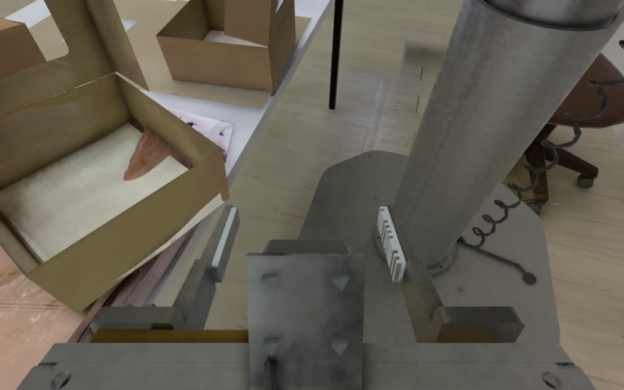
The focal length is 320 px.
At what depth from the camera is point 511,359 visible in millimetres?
86

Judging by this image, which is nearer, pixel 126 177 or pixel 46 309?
pixel 46 309

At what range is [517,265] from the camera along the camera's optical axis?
746 millimetres

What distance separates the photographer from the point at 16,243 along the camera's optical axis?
259 millimetres

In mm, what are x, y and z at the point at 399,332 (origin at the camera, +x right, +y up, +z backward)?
(181, -284, -663)

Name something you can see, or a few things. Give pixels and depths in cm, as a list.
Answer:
- open brown window box [256, 71]: 45.4 cm

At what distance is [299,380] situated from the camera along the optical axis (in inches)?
3.04

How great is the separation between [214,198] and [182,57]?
0.879 feet

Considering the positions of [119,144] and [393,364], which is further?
[119,144]

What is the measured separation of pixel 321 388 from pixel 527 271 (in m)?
0.843

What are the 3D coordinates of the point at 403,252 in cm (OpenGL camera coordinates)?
(4.1, -2.6, -14.3)

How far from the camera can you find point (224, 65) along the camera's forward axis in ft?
1.495

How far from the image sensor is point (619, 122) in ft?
3.427

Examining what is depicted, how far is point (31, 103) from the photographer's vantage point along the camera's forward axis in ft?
0.934

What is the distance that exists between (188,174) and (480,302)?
27.25 inches

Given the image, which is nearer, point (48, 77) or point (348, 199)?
point (48, 77)

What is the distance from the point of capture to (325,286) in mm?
73
